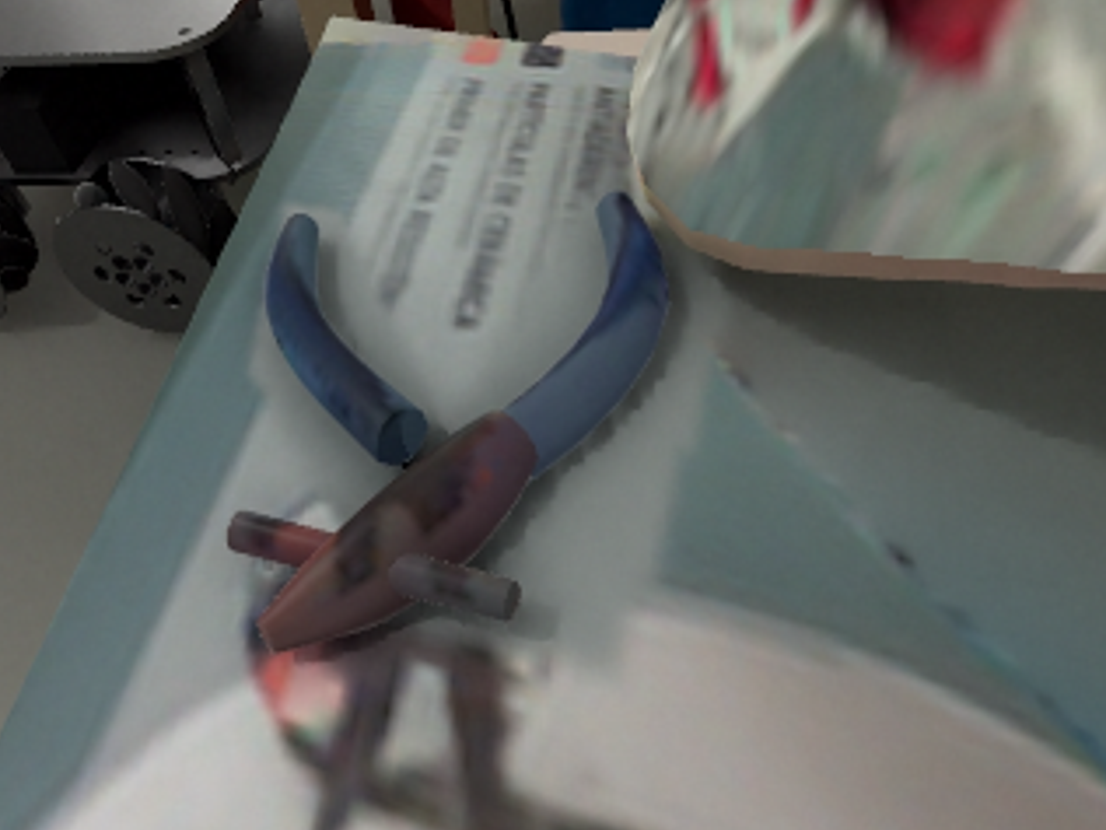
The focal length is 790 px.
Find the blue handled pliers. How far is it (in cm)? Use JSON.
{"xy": [379, 565], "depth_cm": 11.6}
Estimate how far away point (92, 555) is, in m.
0.135
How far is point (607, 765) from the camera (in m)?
0.105
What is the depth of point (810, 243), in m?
0.117
